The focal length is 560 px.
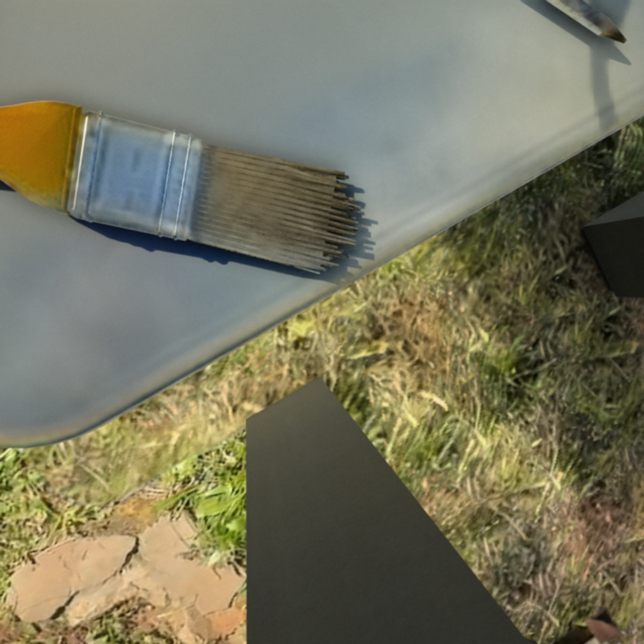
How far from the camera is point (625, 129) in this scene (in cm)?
93.4

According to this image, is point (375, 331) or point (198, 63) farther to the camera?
point (375, 331)

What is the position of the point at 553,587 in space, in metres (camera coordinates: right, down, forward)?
(0.400, 0.458, 0.966)

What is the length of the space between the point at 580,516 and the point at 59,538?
0.84 meters

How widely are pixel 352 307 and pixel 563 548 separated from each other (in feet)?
1.83

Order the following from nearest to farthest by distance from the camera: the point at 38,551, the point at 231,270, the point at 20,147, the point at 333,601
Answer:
the point at 20,147 → the point at 231,270 → the point at 333,601 → the point at 38,551

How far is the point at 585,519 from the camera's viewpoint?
96.8 cm

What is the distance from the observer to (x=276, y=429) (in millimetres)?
712

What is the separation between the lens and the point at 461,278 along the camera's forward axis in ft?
2.97

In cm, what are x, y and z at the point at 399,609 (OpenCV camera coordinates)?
(3.9, 14.6, 28.5)

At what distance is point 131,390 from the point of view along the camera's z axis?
0.508ft

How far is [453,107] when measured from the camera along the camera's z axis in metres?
0.16

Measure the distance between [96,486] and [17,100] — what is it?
0.80 m

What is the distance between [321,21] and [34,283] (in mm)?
105

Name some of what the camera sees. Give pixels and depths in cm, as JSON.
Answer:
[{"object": "paint brush", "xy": [84, 177], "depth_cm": 13.5}]

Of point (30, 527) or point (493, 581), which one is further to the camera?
point (493, 581)

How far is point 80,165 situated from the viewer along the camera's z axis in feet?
0.44

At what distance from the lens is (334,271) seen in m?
0.16
